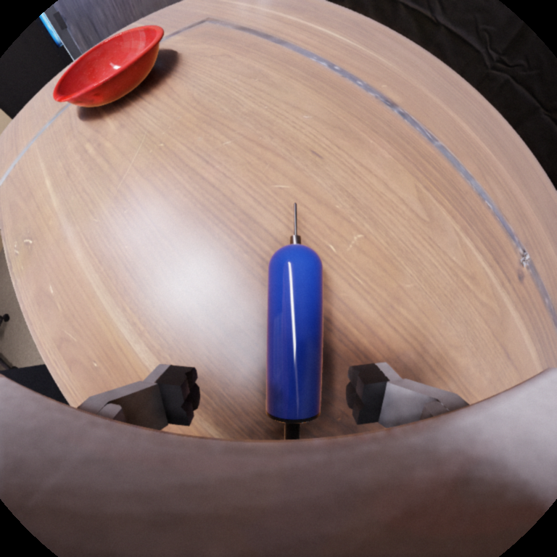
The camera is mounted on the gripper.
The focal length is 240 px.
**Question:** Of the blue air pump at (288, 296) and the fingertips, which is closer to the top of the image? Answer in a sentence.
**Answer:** The blue air pump at (288, 296) is nearer the top of the image than the fingertips.

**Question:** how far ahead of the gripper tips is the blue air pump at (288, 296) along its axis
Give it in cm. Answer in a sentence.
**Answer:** Only counting the approach direction, the blue air pump at (288, 296) is forward of the fingertip plane by 5.4 cm.

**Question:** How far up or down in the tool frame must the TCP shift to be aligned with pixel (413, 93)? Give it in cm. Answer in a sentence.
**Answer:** The gripper's vertical error to pixel (413, 93), expressed in its own frame, is 26.6 cm up.

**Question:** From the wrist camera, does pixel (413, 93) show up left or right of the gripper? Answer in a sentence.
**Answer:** Compared with the jaws, pixel (413, 93) is off to the right.

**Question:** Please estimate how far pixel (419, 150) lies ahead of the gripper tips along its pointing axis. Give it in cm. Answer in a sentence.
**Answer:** The forward offset of pixel (419, 150) from the gripper's fingertips along the tool axis is 13.1 cm.

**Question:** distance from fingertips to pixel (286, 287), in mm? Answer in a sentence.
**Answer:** The separation between the fingertips and pixel (286, 287) measures 64 mm.

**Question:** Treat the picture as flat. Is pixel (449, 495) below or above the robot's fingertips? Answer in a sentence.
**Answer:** Pixel (449, 495) appears below the robot's fingertips in the picture.

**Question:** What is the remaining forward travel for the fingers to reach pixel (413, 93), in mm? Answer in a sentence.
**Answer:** Measured along the approach axis, the fingertips are short of pixel (413, 93) by 161 mm.

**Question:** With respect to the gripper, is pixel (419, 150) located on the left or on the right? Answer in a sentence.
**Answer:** To grasp pixel (419, 150), the jaws have to slide right.

